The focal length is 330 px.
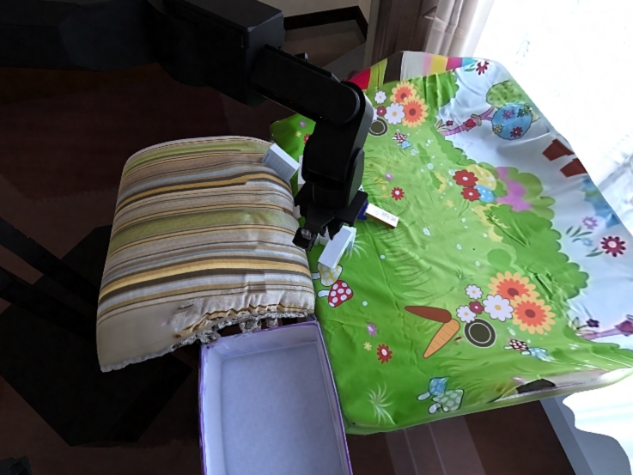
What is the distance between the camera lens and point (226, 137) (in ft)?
2.96

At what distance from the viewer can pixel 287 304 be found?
2.163 ft

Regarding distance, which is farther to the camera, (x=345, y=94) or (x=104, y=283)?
(x=104, y=283)

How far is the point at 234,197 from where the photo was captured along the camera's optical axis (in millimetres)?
750

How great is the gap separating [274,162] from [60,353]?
0.91 metres

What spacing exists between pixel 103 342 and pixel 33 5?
20.45 inches

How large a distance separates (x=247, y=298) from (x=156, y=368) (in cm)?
55.6

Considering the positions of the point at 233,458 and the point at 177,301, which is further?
the point at 233,458

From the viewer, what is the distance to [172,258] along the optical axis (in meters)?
0.62

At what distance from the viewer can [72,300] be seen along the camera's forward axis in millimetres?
1073

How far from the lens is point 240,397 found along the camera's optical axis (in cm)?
70.9

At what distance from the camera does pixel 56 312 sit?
85.5cm

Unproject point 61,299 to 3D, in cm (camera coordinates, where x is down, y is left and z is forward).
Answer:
(21.8, 88.8, 107.5)

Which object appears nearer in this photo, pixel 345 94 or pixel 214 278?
pixel 345 94

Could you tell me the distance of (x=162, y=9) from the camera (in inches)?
18.09

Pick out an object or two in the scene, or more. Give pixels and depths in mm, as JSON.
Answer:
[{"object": "striped cushion", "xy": [218, 270], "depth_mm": 617}, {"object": "large white carton", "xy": [341, 240], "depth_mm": 686}, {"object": "lavender storage box", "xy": [274, 446], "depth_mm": 656}]

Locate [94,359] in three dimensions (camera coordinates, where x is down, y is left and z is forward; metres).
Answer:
(0.385, 0.698, 0.961)

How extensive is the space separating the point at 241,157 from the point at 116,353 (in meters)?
0.51
